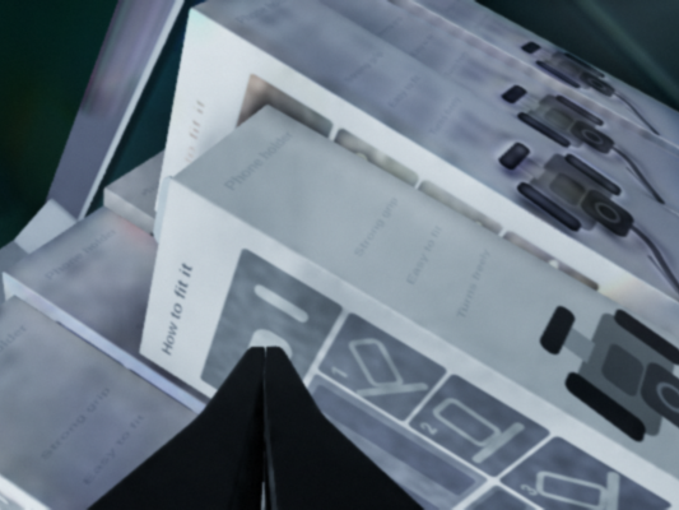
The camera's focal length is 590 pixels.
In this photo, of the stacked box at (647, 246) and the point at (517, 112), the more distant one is the point at (517, 112).
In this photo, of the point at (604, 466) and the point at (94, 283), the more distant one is the point at (94, 283).
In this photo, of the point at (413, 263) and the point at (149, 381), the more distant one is the point at (149, 381).
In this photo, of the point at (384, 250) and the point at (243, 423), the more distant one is the point at (384, 250).
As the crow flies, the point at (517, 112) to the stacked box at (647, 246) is 54 mm.
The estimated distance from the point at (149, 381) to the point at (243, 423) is 99 mm.
